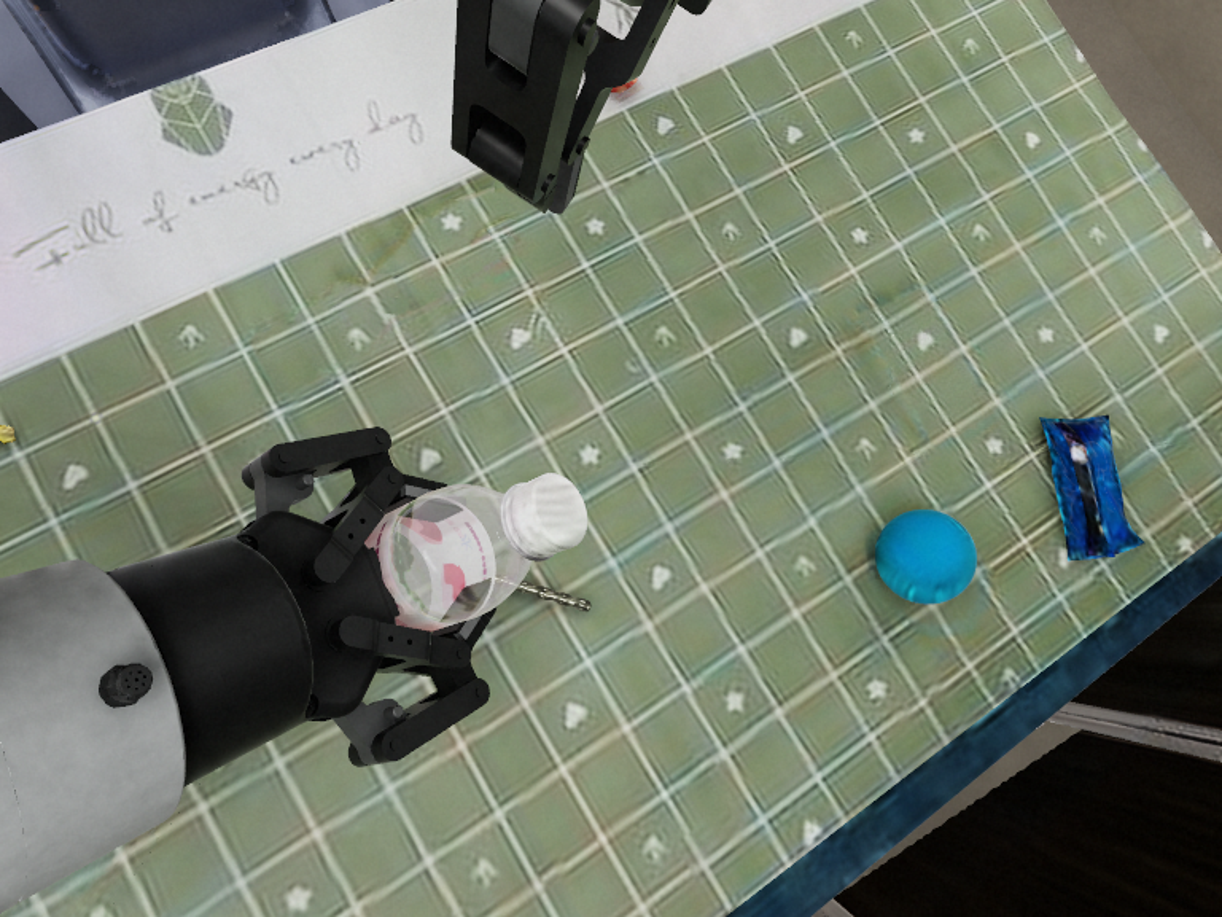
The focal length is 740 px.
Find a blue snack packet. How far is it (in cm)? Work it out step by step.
Position in the image: (1090, 443)
Edges: (1078, 418), (1107, 556)
Apparent size = √((1107 - 1078)² + (556 - 418)²) = 141 px
Real size ≈ 10.9 cm
Depth = focal length × real size / apparent size = 740 × 10.9 / 141 = 57.2 cm
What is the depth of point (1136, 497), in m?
0.594
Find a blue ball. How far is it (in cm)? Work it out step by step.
Position in the image: (910, 553)
Edges: (926, 509), (926, 604)
Apparent size = 604 - 509 = 95 px
Real size ≈ 6.5 cm
Depth = focal length × real size / apparent size = 740 × 6.5 / 95 = 50.6 cm
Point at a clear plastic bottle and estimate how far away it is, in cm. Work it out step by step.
Position in the image: (446, 578)
Edges: (435, 490), (483, 612)
Apparent size = √((483 - 435)² + (612 - 490)²) = 131 px
Real size ≈ 5.6 cm
Depth = focal length × real size / apparent size = 740 × 5.6 / 131 = 31.6 cm
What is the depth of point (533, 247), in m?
0.547
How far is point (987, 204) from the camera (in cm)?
62.3
